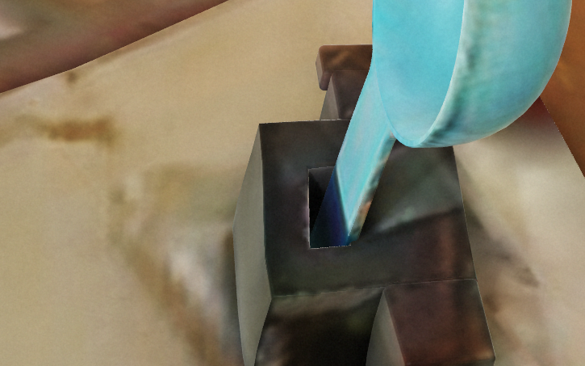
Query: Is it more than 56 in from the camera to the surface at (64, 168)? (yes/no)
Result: no
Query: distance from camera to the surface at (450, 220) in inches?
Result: about 34.1 in
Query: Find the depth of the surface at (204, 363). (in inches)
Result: about 34.8 in
